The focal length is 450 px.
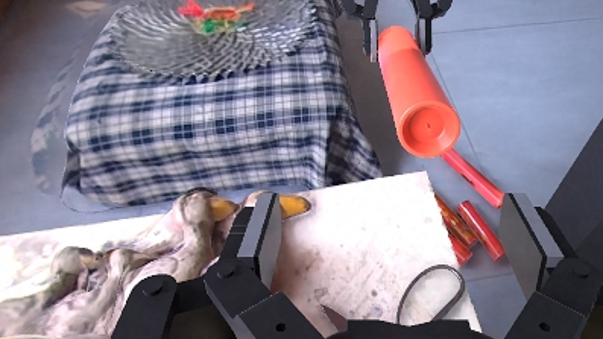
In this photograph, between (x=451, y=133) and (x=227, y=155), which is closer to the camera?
(x=451, y=133)

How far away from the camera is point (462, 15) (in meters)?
1.424

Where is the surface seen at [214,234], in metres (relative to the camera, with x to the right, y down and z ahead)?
(-0.078, 0.058, 0.453)

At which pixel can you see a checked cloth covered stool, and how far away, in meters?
(286, 116), 0.914 meters

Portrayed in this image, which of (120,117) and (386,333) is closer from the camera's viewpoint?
(386,333)

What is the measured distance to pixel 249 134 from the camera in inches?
36.41

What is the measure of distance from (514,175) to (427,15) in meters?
0.783

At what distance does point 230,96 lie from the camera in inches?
36.55

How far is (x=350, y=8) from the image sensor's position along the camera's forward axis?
1.331ft

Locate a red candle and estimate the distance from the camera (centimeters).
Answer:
(418, 102), 25.4 centimeters

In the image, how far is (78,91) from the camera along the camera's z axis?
993mm

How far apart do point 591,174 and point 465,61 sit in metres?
0.714

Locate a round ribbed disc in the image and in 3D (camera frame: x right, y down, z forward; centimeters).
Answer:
[217,34], at (-19.5, -33.0, 107.9)

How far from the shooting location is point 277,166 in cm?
100.7

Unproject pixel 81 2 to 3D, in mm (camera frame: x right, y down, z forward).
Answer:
(-760, -596, 1617)

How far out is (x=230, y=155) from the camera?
0.972 m

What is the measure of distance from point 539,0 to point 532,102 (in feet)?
1.737

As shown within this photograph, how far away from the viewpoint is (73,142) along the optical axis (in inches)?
37.06

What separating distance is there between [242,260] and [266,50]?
92.2 centimetres

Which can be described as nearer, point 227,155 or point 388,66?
point 388,66
